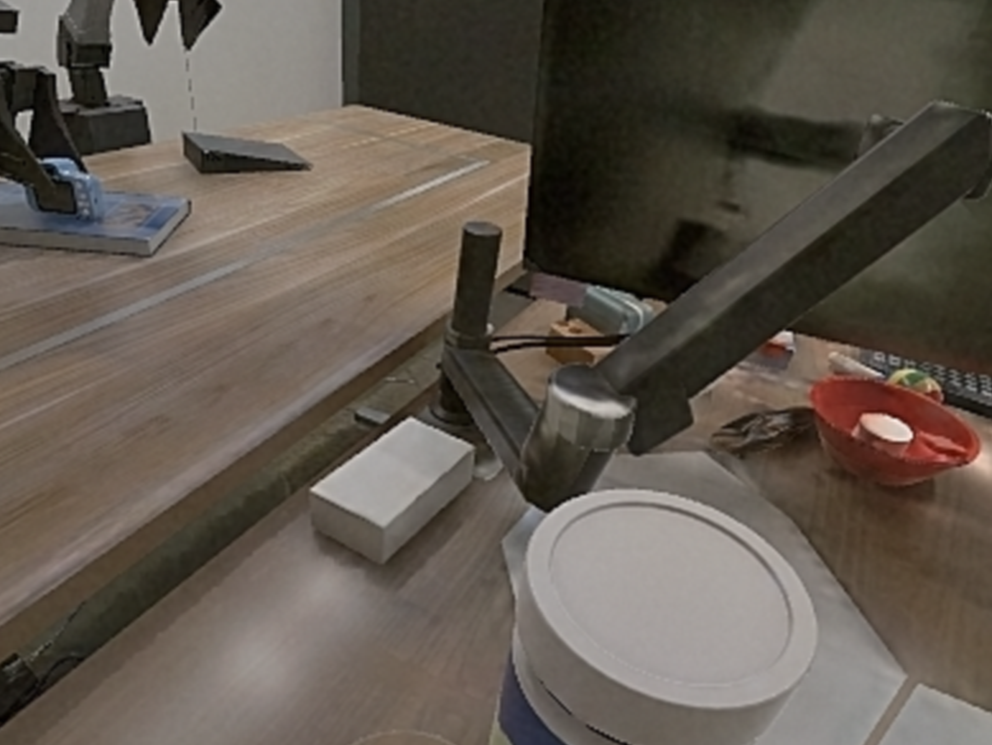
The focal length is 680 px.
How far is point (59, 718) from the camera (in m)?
0.41
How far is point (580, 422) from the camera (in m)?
0.40
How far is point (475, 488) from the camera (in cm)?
62.5
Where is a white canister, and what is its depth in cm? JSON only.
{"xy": [603, 634], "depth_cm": 23.7}
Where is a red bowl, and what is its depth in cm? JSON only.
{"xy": [865, 424], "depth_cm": 71.9}
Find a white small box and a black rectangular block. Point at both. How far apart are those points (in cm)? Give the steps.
White small box: at (371, 524), depth ≈ 51.5 cm
Black rectangular block: at (233, 162), depth ≈ 113.9 cm
Gap in the image plane ≈ 64.7 cm
Depth gap = 113.9 − 51.5 = 62.4 cm
Total distance = √(gap in the image plane² + depth gap²) = √(64.7² + 62.4²) = 89.9 cm
